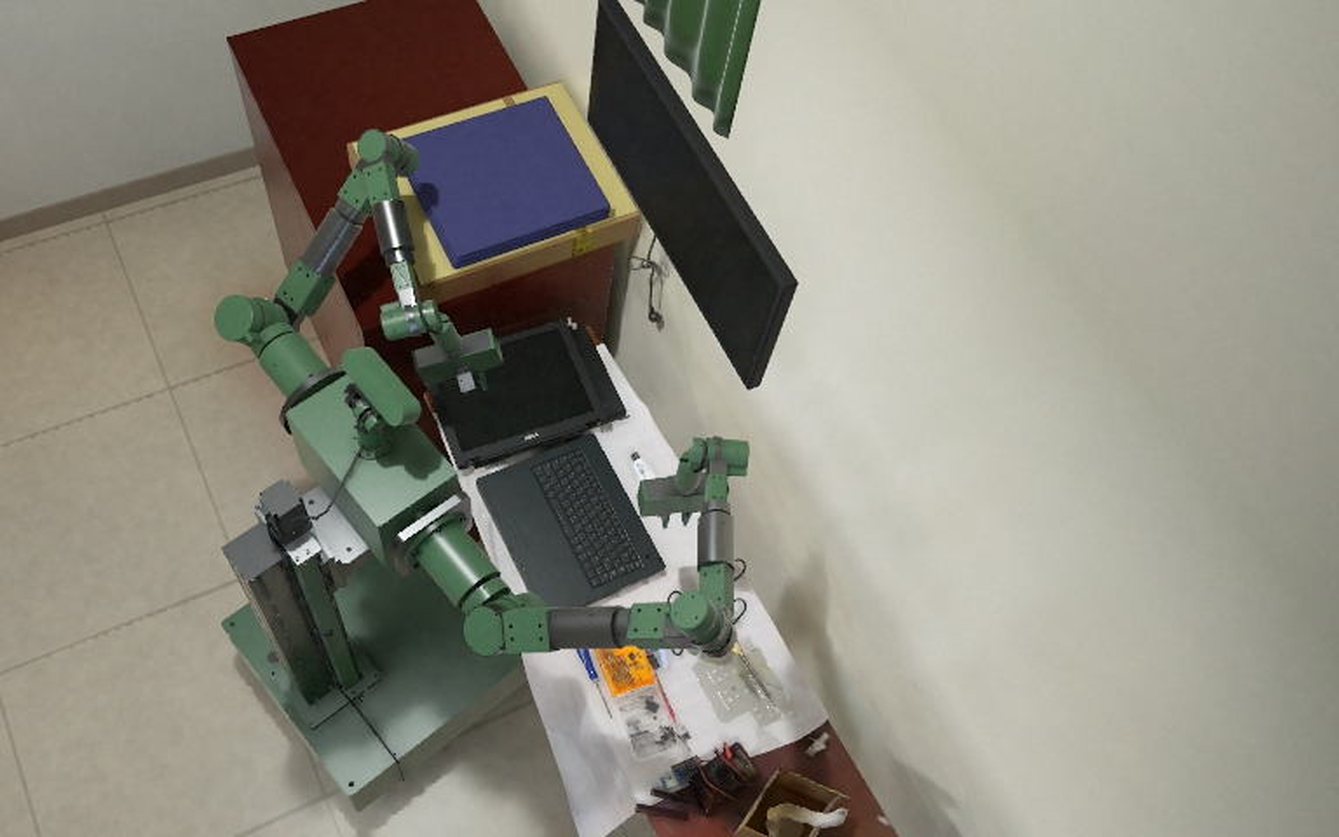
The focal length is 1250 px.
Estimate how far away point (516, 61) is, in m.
3.04
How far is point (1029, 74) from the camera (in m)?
1.39
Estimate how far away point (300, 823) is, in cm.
290.9
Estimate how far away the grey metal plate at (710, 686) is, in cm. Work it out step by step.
True size ≈ 14.1 cm
Edge pixels: (711, 705), (773, 672)
Size in the image = √((773 - 711)² + (705 - 672)²) = 70 px
Depth = focal length · true size / size in the image = 1250 · 14.1 / 70 = 251.8 cm
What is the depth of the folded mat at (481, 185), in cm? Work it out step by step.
True size ≈ 35.1 cm
Edge pixels: (422, 206), (580, 153)
Size in the image = √((580 - 422)² + (206 - 153)²) = 167 px
Depth = focal length · true size / size in the image = 1250 · 35.1 / 167 = 262.7 cm
